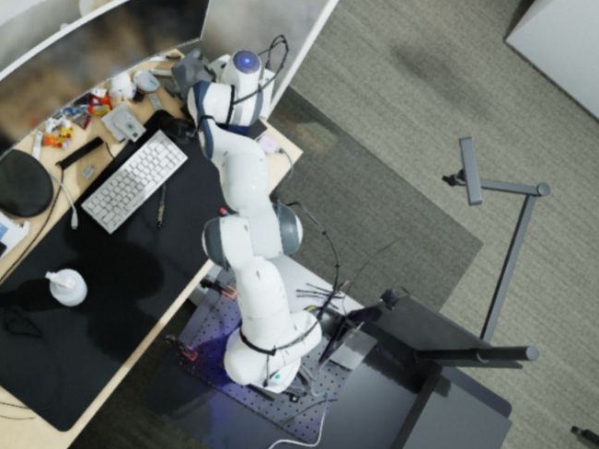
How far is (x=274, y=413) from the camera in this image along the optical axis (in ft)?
6.668

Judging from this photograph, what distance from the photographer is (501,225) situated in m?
3.154

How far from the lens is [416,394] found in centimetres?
216.1

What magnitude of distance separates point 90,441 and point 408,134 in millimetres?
1837

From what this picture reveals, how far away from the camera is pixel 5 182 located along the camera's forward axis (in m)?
1.897

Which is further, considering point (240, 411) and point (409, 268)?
point (409, 268)

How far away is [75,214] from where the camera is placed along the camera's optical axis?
1973mm

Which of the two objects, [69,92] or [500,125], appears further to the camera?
[500,125]

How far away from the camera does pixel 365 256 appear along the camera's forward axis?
9.758 ft

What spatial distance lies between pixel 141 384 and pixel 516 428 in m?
1.595

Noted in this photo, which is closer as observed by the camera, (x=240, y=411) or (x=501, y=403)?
(x=240, y=411)

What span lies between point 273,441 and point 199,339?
0.371m

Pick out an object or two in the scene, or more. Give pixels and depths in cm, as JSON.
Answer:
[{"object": "white keyboard", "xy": [121, 191], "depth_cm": 199.2}, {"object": "black oval disc", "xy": [16, 184], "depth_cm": 190.3}, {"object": "monitor", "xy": [143, 23], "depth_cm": 177.9}]

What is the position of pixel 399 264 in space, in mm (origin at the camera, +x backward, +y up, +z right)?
(-3005, -172, 429)

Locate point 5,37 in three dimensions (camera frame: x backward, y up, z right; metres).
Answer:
(-1.984, 0.538, -0.844)

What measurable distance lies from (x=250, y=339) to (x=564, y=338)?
2013mm

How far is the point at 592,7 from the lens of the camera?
9.265 ft

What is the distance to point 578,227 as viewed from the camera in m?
3.248
